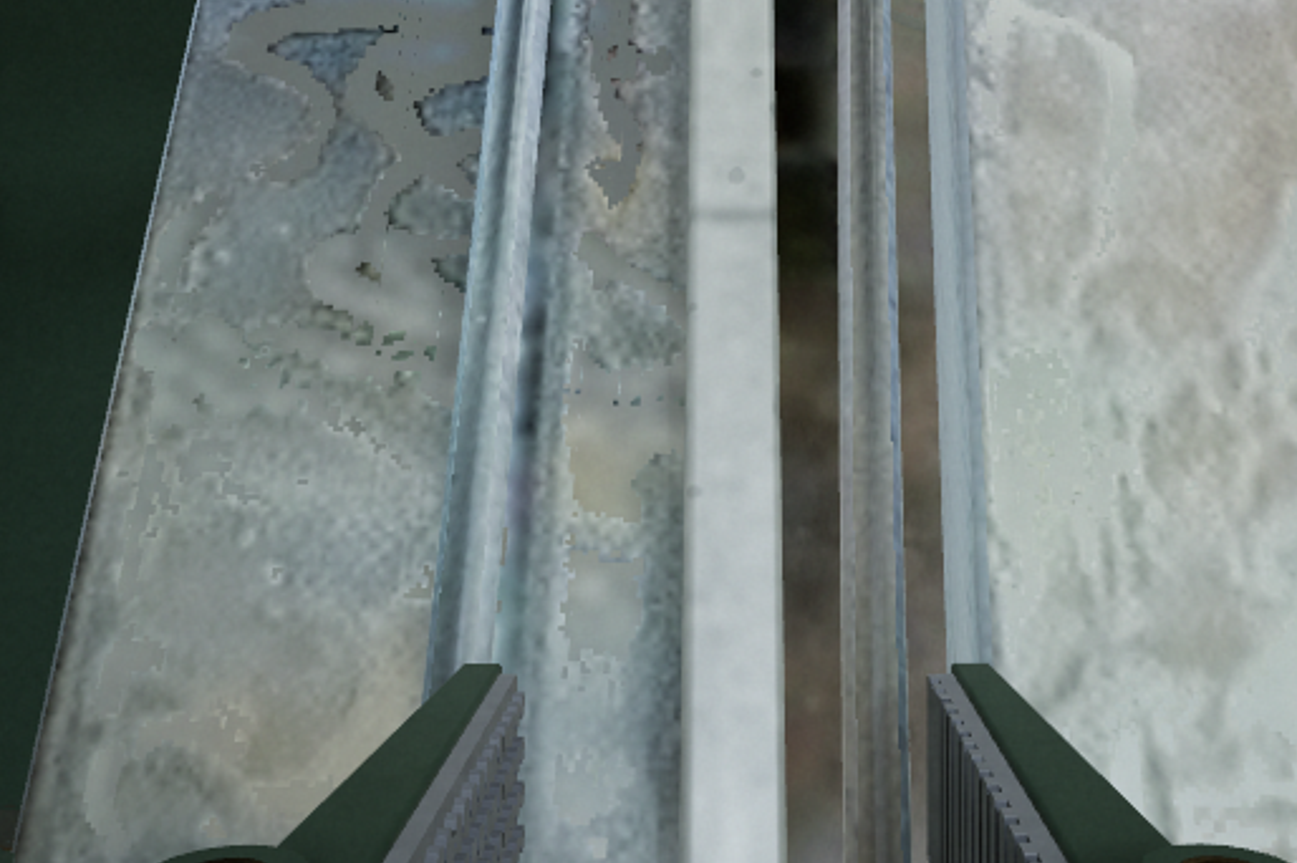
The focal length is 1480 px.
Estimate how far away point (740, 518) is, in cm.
19.5
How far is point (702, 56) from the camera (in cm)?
22.5
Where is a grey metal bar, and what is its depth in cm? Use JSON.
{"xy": [735, 682], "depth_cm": 18.6}
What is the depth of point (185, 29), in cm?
95.7
